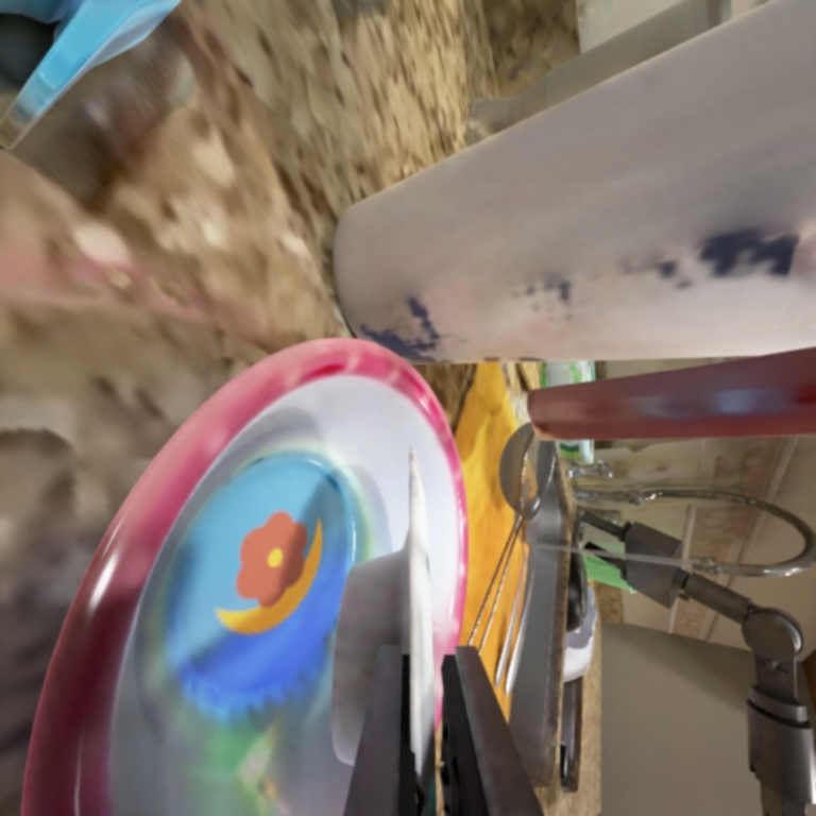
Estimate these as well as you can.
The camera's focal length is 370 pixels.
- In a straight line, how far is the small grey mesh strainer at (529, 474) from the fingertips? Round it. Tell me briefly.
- About 13 inches.
